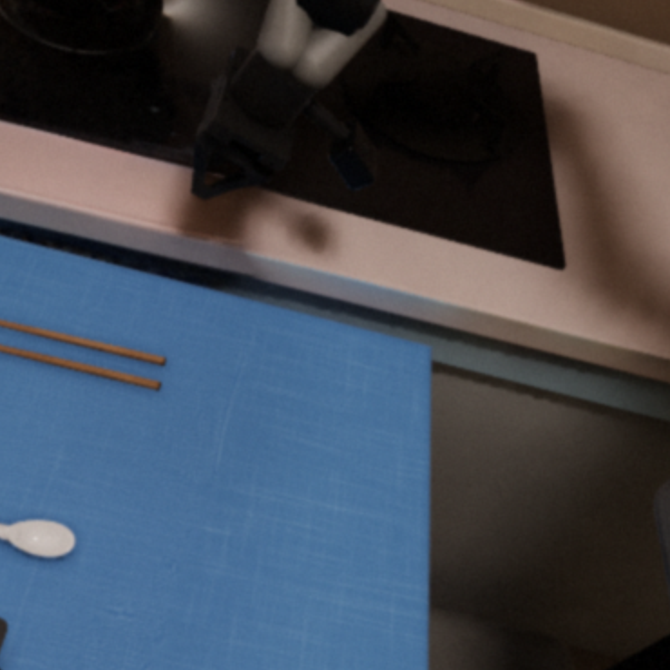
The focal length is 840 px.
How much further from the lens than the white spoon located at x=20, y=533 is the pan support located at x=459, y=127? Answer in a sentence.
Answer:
Measured from the camera, the pan support located at x=459, y=127 sits behind the white spoon located at x=20, y=533 by 357 millimeters.
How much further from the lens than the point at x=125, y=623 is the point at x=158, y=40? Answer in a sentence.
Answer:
Measured from the camera, the point at x=158, y=40 sits behind the point at x=125, y=623 by 317 millimeters.
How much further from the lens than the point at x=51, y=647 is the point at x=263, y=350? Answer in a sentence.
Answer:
Measured from the camera, the point at x=263, y=350 sits behind the point at x=51, y=647 by 198 millimeters.
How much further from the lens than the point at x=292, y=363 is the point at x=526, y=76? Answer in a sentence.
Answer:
Measured from the camera, the point at x=526, y=76 sits behind the point at x=292, y=363 by 315 millimeters.
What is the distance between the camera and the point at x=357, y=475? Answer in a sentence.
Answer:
The z-distance from the camera to the point at x=357, y=475 is 750 millimeters.
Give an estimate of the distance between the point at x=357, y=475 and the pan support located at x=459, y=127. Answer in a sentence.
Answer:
The 3D distance between the point at x=357, y=475 and the pan support located at x=459, y=127 comes to 456 millimeters.
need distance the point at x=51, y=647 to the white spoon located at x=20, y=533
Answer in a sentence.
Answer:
The estimated distance from the white spoon located at x=20, y=533 to the point at x=51, y=647 is 84 millimeters.
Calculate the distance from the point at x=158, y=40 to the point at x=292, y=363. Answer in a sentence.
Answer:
In the real scene, the point at x=158, y=40 and the point at x=292, y=363 are separated by 428 millimeters, point to point.
